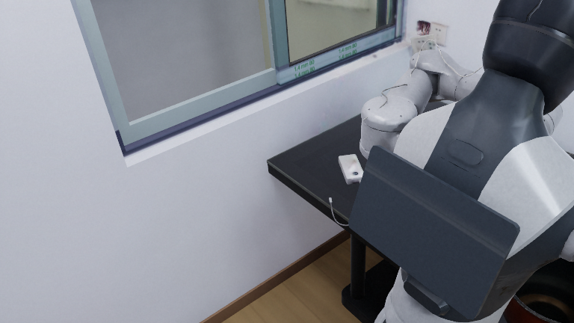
**How far apart, point to point, are the spot at pixel column 414, row 77 and the white power bank seen at column 350, row 164 (mm)?**
681

**How far apart, point to point, are the spot at pixel column 494, row 93 and the spot at pixel column 448, row 91 (mm)?**
410

**How far apart, point to point, are the spot at pixel column 549, row 7 and the spot at pixel column 552, row 226 (mm)?**
312

**How far apart, point to point, are the spot at pixel column 392, row 167 and the spot at pixel column 384, row 174 (mm)?**
23

**camera to the white power bank seen at column 350, row 164 distance pls
Answer in mm.**
1746

**Estimate the distance from the camera to the spot at pixel column 549, row 7. Answer in mm.**
636

**What's the distance from my viewpoint to the spot at pixel column 494, row 93 (mm)?**
718

